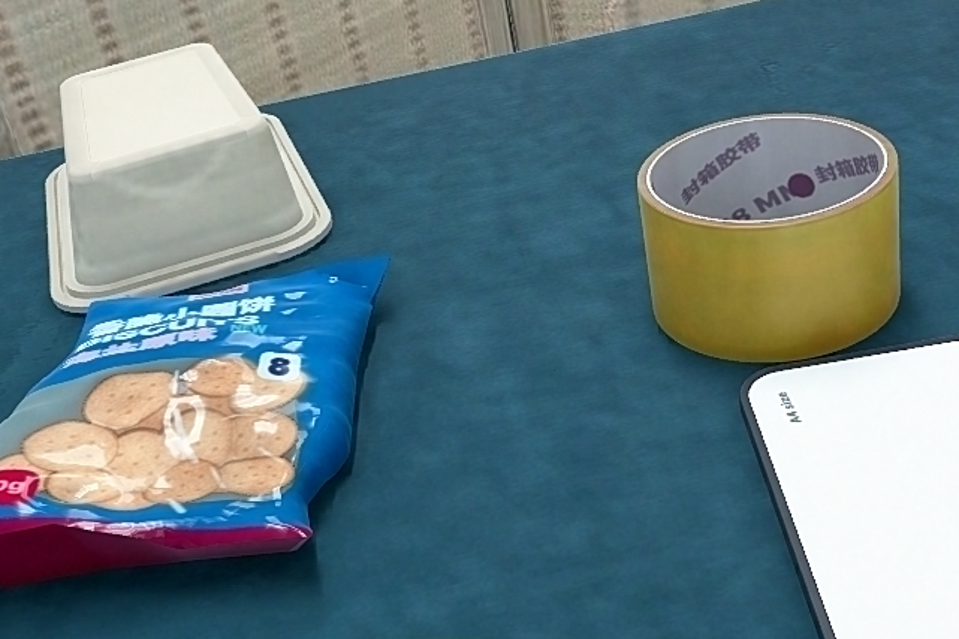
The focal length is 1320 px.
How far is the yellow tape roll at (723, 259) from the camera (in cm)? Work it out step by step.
True size ~ 8.2 cm
Opposite edges: (644, 239), (899, 236)
Size in pixels = sqrt((899 - 644)**2 + (239 - 236)**2) = 255 px
Distance from the camera = focal length * true size / size in pixels = 1320 * 8.2 / 255 = 42.4 cm
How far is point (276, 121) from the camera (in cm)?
68.1
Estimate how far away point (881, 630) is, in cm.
32.1
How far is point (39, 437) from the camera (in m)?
0.412
